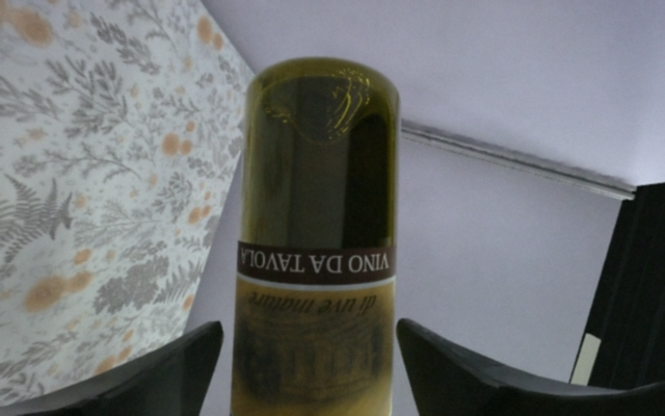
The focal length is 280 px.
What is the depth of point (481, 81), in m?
0.47
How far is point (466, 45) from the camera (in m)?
0.40
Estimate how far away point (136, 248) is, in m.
0.48
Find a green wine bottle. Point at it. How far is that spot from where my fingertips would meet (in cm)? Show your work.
Where the fingertips would meet: pixel (308, 316), depth: about 13.3 cm
Green wine bottle: pixel (324, 318), depth: about 9.9 cm
Forward = object depth - fingertip depth = 9.9 - 13.3 = -3.4 cm
Right of the fingertips: about 0.9 cm
Down from the fingertips: about -1.2 cm
Distance = sqrt(forward^2 + right^2 + down^2) = sqrt((-3.4)^2 + 0.9^2 + (-1.2)^2) = 3.7 cm
